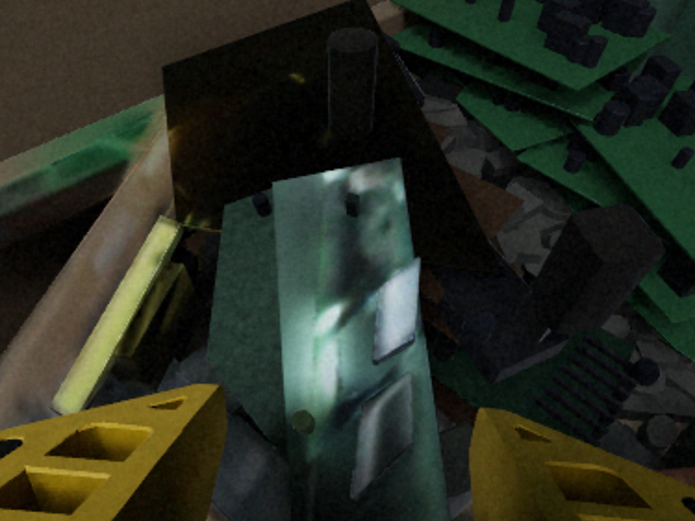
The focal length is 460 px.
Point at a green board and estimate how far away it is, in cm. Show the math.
Pixel: (358, 342)
Edges: (237, 400), (431, 375)
Size in the image = √((431 − 237)² + (400 − 375)²) = 196 px
True size ≈ 5.9 cm
Distance = focal length × true size ÷ size in the image = 460 × 5.9 ÷ 196 = 13.8 cm
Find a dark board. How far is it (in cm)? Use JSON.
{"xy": [240, 112], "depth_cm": 21.4}
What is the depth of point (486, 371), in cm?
15.9
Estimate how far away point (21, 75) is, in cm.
21.4
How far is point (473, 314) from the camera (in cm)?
15.6
